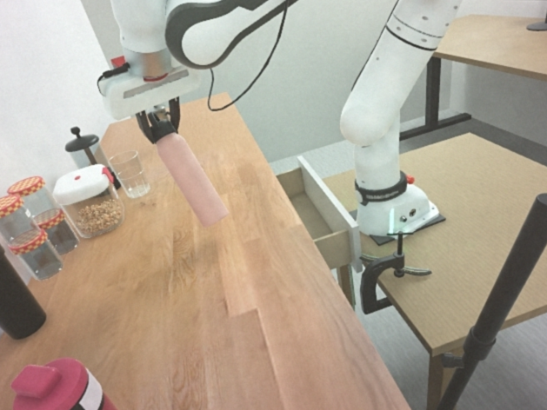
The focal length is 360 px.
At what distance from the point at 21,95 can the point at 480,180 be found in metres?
1.407

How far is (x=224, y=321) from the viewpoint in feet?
2.088

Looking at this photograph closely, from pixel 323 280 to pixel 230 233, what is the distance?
27.9 cm

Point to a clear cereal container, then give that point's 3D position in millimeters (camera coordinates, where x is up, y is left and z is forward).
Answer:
[82,207], at (-5, 488, 919)

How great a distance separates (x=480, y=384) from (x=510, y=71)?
1.237 metres

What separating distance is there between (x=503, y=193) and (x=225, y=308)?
84.9cm

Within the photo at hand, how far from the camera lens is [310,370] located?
528mm

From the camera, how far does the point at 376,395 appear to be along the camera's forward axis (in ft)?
1.575

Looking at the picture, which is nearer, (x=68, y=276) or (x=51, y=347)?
(x=51, y=347)

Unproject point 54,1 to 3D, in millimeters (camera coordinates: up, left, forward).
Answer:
(919, 988, 1627)

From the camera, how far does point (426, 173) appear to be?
1.180 meters

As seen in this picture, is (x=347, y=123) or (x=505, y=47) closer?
(x=347, y=123)

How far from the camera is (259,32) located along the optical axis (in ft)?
7.844

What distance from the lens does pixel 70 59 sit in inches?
63.01

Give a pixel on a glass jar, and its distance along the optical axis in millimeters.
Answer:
[23, 222], 779 millimeters

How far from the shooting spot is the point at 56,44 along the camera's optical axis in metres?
1.489

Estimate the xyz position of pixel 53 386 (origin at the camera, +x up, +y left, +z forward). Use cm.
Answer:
(-14.5, 17.6, 28.8)

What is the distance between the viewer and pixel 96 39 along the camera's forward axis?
2.172 metres

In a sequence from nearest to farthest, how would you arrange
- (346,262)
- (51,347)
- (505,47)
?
(51,347) < (346,262) < (505,47)
